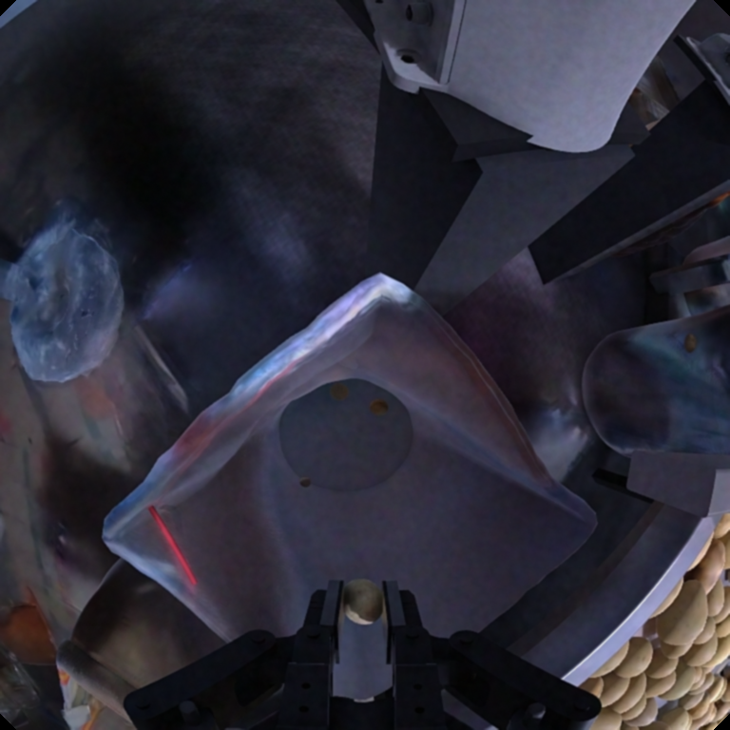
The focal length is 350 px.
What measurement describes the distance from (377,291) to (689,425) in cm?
75.1

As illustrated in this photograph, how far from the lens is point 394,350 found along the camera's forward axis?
0.867 ft

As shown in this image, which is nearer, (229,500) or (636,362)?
(229,500)

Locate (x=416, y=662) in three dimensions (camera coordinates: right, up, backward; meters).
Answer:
(0.016, -0.092, -0.079)

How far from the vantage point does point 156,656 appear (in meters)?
0.287

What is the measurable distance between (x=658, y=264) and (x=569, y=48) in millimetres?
1255

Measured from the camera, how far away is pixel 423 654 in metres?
0.083

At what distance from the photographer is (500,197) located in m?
0.196

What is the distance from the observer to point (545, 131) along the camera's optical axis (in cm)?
13.9

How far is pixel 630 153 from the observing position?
16.3 cm

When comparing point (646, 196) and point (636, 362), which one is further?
point (636, 362)

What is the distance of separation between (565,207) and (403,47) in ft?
0.639

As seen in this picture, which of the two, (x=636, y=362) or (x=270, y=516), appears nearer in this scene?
(x=270, y=516)

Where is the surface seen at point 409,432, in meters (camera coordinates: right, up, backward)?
(0.081, -0.125, -0.627)

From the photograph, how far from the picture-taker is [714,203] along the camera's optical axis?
0.451 meters

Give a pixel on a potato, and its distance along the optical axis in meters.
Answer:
(361,612), 0.124 meters

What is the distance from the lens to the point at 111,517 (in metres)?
0.158

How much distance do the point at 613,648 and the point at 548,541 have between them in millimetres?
126
